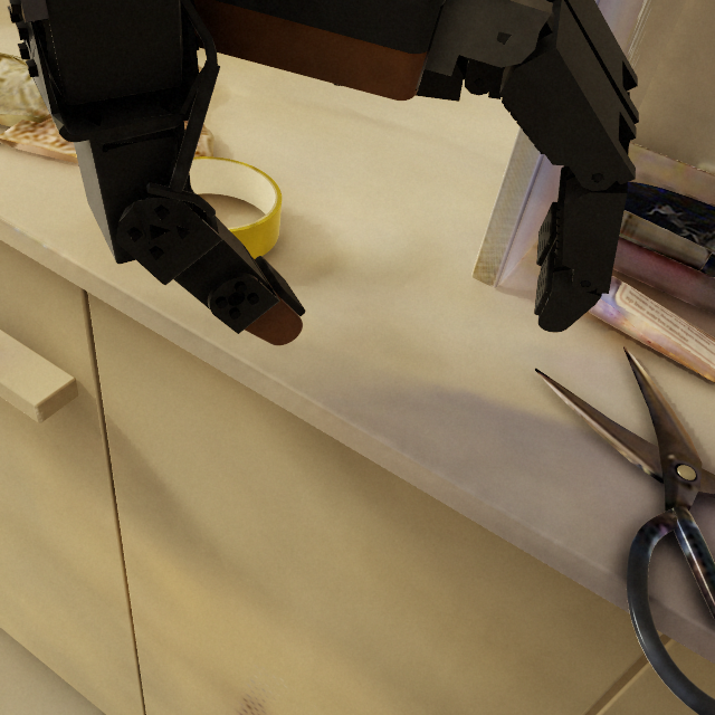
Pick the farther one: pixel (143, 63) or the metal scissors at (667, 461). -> the metal scissors at (667, 461)
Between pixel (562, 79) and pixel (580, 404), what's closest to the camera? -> pixel (562, 79)
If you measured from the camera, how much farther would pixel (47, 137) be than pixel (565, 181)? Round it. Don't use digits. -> nine inches
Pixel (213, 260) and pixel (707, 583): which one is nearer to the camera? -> pixel (213, 260)
